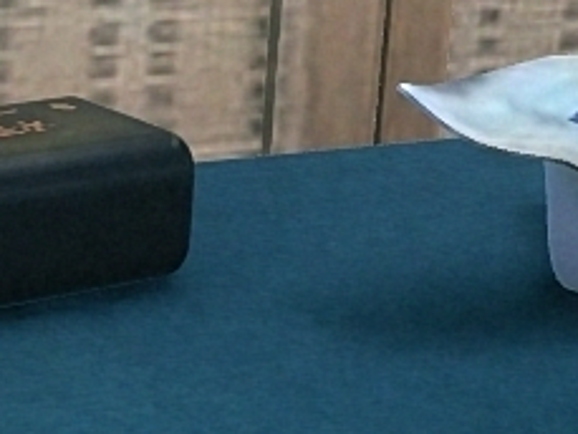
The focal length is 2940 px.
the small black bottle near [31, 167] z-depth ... 22.2 in
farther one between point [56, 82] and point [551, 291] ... point [56, 82]
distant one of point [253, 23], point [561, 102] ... point [253, 23]
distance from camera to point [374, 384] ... 21.5 in
